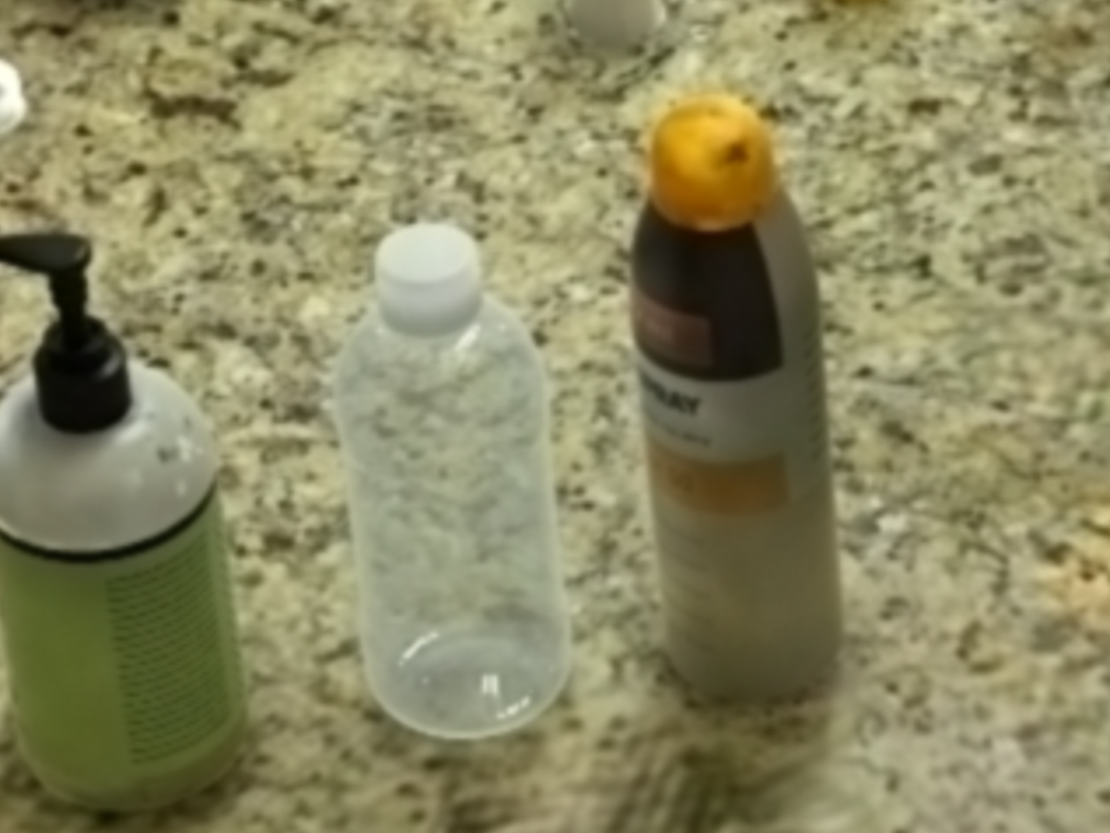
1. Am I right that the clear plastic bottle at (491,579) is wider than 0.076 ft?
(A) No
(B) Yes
B
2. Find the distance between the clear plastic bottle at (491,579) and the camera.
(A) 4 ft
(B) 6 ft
B
